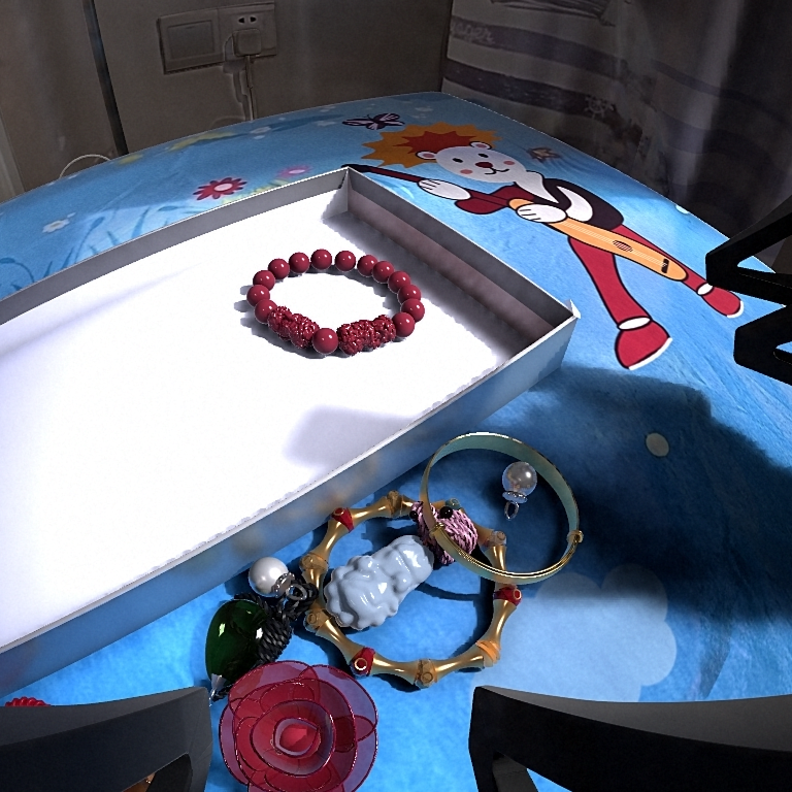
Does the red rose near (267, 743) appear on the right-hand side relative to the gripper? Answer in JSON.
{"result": false}
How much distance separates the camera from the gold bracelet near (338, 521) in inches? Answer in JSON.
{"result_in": 6.6}
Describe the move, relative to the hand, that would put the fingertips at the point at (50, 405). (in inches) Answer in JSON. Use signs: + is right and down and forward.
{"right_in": -5.3, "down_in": -2.6, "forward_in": 5.0}
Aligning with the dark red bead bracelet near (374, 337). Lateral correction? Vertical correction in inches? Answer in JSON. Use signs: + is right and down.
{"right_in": 0.7, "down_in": -3.8}
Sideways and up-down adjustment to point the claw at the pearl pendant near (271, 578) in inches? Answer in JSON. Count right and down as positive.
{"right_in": -0.8, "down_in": -0.3}
